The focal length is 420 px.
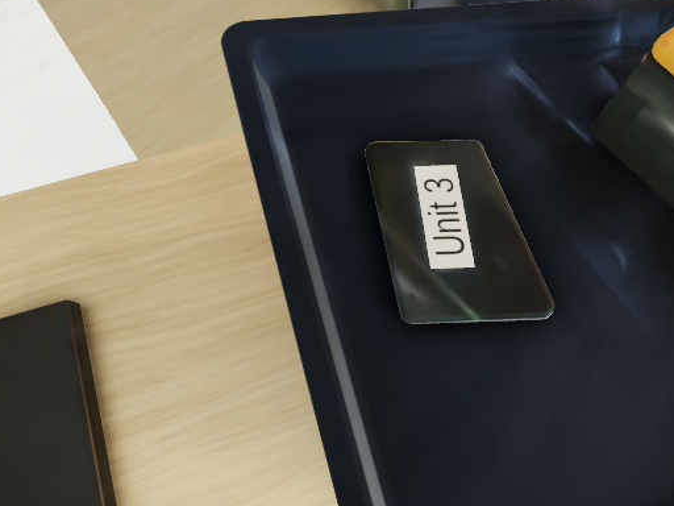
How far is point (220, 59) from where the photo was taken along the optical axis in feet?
5.05

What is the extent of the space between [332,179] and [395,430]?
0.17m

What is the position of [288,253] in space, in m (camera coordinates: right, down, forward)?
(-0.022, 0.002, 0.265)

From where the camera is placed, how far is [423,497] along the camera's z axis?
0.769ft

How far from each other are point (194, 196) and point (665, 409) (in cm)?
48.1

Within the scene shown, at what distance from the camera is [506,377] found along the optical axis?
0.25 metres

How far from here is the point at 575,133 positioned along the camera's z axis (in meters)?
0.29

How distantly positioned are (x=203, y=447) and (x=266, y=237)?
0.21 m

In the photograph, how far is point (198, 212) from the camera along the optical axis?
503mm

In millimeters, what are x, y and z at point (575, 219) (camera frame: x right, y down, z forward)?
(176, -24, 273)

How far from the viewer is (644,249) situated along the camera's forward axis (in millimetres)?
258

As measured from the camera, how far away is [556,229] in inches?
10.74

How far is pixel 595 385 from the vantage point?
236 millimetres

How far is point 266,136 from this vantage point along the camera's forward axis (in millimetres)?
293

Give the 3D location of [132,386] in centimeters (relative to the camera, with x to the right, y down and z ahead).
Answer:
(-18.3, 13.2, 45.2)

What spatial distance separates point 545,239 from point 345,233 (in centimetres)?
14.0

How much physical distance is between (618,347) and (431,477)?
0.15m
